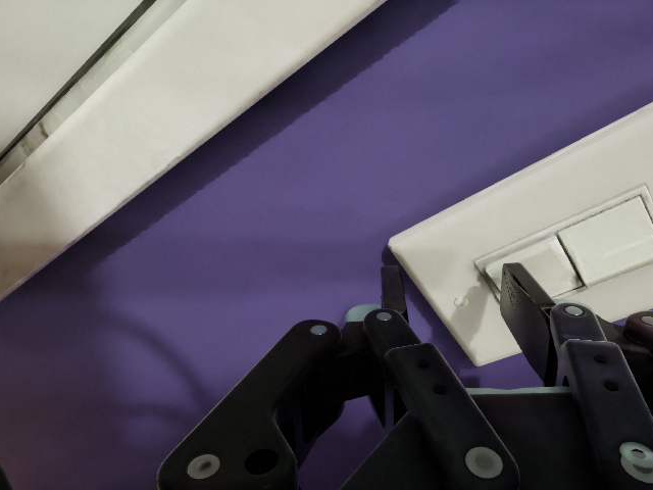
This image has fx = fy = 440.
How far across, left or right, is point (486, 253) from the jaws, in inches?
About 0.7 in right, I think.

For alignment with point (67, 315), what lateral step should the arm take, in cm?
20.5 cm left, roughly.

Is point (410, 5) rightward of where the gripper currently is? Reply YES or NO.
NO

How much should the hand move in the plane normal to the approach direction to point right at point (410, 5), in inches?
Shift 0.7 in left and 3.9 in up.

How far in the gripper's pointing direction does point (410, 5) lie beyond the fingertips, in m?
Estimated 0.012 m.

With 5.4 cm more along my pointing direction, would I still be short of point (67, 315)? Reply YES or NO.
YES

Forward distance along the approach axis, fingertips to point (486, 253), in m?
Roughly 0.012 m ahead of the tips.

